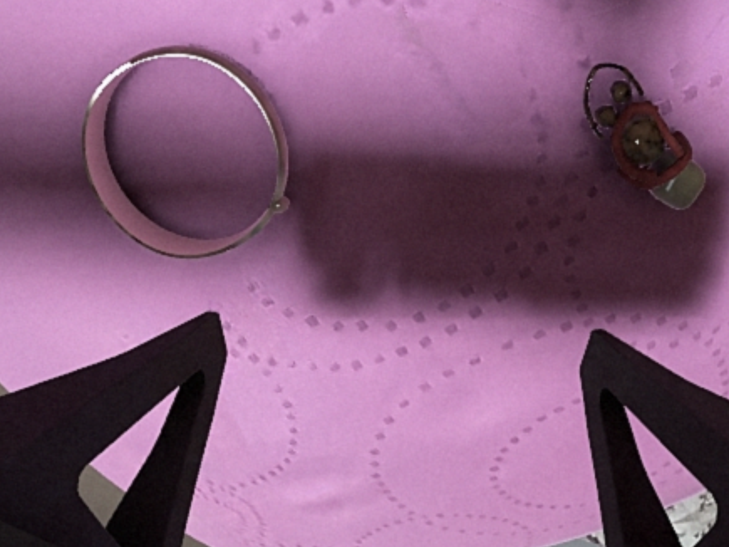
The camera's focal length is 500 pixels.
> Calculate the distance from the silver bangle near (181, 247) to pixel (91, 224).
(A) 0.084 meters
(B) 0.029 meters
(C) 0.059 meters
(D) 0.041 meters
(D) 0.041 meters
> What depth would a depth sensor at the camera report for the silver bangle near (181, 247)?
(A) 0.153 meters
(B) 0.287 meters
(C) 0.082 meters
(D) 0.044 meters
(A) 0.153 meters
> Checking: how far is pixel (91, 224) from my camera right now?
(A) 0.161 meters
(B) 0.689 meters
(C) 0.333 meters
(A) 0.161 meters
